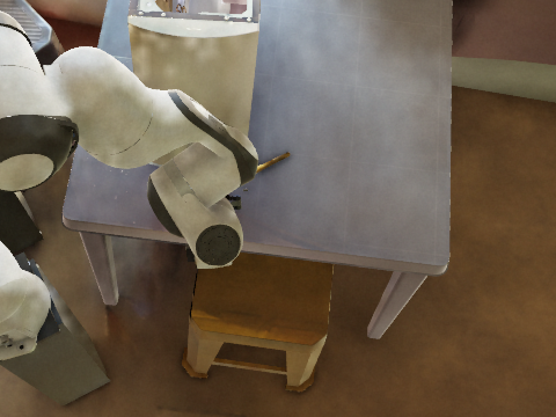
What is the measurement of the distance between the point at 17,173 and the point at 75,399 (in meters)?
1.362

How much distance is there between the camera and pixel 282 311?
164.5 cm

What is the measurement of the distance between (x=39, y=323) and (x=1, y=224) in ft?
2.241

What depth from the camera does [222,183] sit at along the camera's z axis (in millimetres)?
1133

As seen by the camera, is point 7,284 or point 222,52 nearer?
point 7,284

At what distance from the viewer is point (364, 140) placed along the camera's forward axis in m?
1.547

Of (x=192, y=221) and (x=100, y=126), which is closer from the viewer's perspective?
(x=100, y=126)

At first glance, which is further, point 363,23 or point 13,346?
point 363,23

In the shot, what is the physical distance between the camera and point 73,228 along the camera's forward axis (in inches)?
57.52

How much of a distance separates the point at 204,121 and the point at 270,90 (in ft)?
1.928

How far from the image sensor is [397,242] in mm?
1470

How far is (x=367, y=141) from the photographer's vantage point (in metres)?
1.547

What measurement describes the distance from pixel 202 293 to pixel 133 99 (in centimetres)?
83.5

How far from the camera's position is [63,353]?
1539 millimetres

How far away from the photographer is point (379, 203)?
4.915 feet

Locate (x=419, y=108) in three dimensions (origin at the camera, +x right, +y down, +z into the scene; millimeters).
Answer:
(298, -210, 1586)

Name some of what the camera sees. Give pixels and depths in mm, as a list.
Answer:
- yellow-orange stool [300,317]: 1643 mm

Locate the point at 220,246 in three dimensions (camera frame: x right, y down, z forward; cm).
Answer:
(-8.6, 5.7, 112.1)
